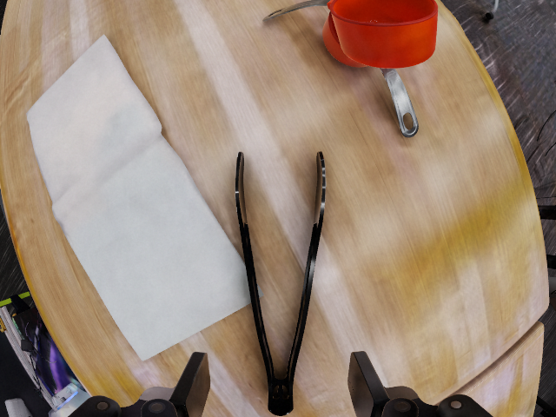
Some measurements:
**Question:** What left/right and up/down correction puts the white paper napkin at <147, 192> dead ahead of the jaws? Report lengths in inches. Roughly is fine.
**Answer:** left 4 inches, up 3 inches

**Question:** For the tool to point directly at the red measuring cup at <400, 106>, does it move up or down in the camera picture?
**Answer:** up

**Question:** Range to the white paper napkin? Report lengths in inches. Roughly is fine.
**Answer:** approximately 8 inches

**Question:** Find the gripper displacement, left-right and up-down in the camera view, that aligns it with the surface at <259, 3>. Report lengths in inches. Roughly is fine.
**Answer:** left 1 inch, up 11 inches

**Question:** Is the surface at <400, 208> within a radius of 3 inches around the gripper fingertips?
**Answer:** no

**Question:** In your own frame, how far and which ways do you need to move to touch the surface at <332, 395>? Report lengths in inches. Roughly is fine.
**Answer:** right 2 inches, down 4 inches, forward 4 inches

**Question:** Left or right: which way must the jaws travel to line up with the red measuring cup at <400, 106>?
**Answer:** right

